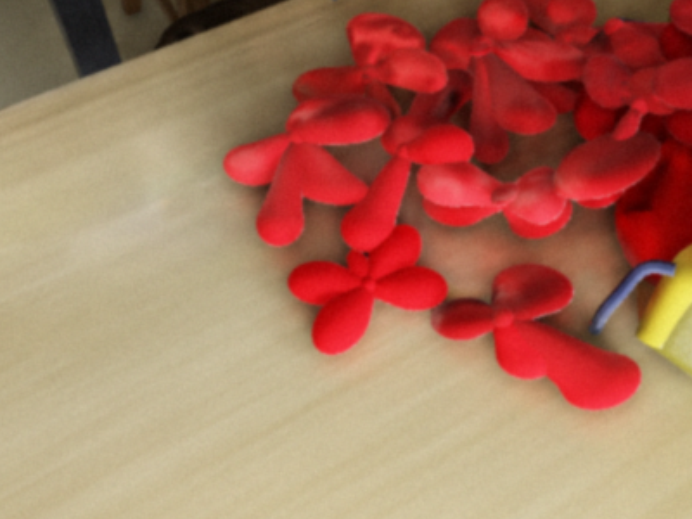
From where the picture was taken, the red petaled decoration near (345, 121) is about 0.729m away.
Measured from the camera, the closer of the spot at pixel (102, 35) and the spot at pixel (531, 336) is the spot at pixel (531, 336).
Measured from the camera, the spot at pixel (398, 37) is 0.767m away.
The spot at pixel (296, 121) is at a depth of 0.735m.
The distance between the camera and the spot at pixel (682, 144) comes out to 0.697m.
